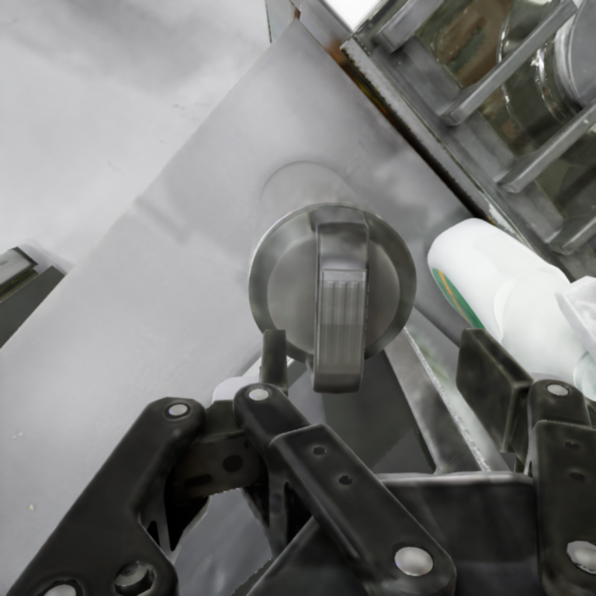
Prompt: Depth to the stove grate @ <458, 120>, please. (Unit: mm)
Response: 314

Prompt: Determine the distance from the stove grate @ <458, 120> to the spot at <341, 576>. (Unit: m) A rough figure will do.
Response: 0.29

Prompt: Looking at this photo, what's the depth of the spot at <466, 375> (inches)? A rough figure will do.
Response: 6

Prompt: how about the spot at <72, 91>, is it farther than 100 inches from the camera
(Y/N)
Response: N

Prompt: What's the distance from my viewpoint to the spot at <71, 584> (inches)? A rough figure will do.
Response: 3

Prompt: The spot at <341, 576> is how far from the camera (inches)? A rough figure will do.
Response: 3

